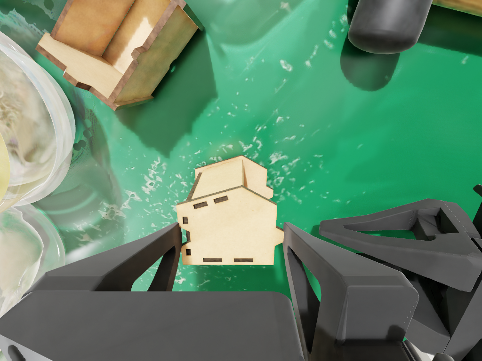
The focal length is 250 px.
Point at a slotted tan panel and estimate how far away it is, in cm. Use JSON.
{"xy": [254, 237], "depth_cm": 14.3}
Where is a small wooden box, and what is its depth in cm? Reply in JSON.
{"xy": [163, 38], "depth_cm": 11.7}
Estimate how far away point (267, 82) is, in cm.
16.8
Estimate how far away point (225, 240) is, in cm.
14.4
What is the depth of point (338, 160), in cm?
18.9
